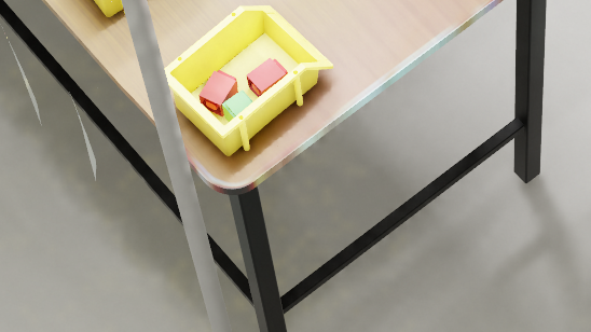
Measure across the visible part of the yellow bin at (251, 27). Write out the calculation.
True size: about 16.9 cm
Edge pixels: (191, 121), (297, 32)
Size in the image = sqrt((297 - 191)^2 + (121 - 32)^2) = 138 px
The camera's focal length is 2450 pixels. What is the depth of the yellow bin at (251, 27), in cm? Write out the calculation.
Depth = focal length * true size / size in the image = 2450 * 16.9 / 138 = 300.0 cm
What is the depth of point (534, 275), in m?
3.65
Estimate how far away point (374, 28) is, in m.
3.01
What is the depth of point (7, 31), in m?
3.91
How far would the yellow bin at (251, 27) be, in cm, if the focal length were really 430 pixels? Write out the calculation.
Depth = focal length * true size / size in the image = 430 * 16.9 / 138 = 52.7 cm
